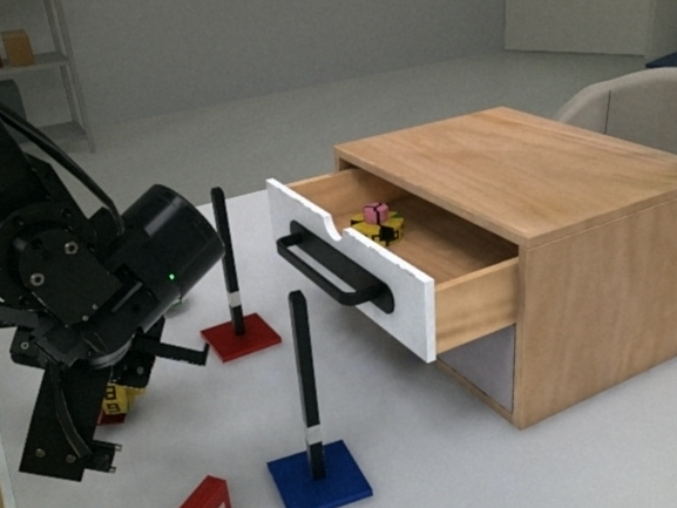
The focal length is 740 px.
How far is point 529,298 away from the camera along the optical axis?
0.65 meters

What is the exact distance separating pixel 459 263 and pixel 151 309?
1.328 ft

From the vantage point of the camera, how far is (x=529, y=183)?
2.424 ft

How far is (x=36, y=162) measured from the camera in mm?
383

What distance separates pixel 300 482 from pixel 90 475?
206 mm

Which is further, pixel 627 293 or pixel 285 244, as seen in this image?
pixel 285 244

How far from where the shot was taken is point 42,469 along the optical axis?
0.51 meters

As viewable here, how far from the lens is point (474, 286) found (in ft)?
2.08

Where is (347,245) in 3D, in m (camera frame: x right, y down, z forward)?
(0.009, -0.008, 0.713)

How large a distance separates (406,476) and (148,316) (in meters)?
0.33

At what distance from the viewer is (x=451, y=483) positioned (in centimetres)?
65.7

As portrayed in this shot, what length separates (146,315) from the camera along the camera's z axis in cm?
44.7

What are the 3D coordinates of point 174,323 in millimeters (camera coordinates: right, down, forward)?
(-211, 89, 961)

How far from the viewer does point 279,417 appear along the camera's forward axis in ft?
2.51

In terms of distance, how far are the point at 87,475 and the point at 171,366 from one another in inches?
7.26

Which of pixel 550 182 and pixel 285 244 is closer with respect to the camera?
pixel 550 182

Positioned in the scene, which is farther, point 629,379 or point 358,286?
point 629,379
